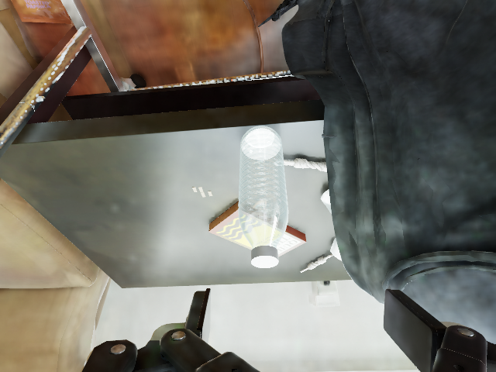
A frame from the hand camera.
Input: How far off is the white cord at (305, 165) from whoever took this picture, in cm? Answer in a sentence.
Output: The white cord at (305, 165) appears at a camera distance of 48.2 cm.
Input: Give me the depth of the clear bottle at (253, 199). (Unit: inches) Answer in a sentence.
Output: Measured from the camera, the clear bottle at (253, 199) is 13.8 in away.
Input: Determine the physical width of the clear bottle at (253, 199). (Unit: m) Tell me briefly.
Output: In reality, the clear bottle at (253, 199) is 0.058 m wide.
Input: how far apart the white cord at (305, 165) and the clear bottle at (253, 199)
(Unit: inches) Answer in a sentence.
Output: A straight line from the white cord at (305, 165) to the clear bottle at (253, 199) would be 6.5 in long.
